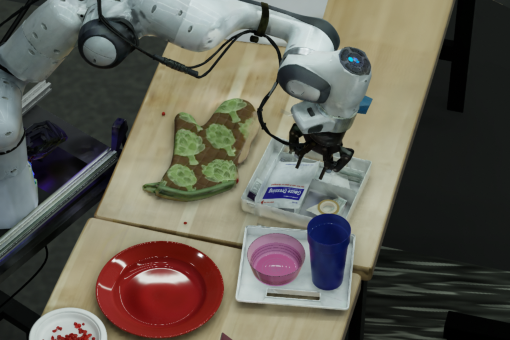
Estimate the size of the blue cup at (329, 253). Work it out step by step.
Actual span ≈ 16.3 cm
Edge pixels: (329, 213), (329, 290)
Span in pixels = 290 − 213 = 77 px
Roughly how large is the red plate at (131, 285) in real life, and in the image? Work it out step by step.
Actual span ≈ 25.9 cm
Edge pixels: (95, 289), (223, 289)
Span in pixels = 223 − 95 = 128 px
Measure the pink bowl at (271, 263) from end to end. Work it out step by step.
Actual span ≈ 11.6 cm
Edge pixels: (247, 259), (304, 259)
Span in pixels = 304 − 247 = 57 px
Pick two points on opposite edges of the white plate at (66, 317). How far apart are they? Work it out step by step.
Actual span ≈ 14.7 cm
Edge pixels: (31, 328), (105, 328)
Span in pixels = 105 − 31 = 74 px
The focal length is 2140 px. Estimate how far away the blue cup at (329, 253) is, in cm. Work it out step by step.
Distance = focal length × actual span / span in pixels = 2140 × 16.3 / 77 = 453.0 cm
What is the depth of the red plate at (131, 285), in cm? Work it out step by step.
Distance = focal length × actual span / span in pixels = 2140 × 25.9 / 128 = 433.0 cm
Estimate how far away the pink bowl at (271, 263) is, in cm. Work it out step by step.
Distance = focal length × actual span / span in pixels = 2140 × 11.6 / 57 = 435.5 cm
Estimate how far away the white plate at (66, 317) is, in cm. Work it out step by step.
Distance = focal length × actual span / span in pixels = 2140 × 14.7 / 74 = 425.1 cm
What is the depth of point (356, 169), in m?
4.542
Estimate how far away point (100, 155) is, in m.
4.725
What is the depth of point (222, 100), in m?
4.747
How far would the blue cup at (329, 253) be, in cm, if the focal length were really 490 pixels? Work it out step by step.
Distance = focal length × actual span / span in pixels = 490 × 16.3 / 77 = 103.7 cm
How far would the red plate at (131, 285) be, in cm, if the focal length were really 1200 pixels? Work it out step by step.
Distance = focal length × actual span / span in pixels = 1200 × 25.9 / 128 = 242.8 cm
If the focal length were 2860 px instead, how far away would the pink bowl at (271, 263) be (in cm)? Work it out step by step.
Distance = focal length × actual span / span in pixels = 2860 × 11.6 / 57 = 582.0 cm
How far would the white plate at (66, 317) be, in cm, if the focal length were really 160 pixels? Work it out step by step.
Distance = focal length × actual span / span in pixels = 160 × 14.7 / 74 = 31.8 cm
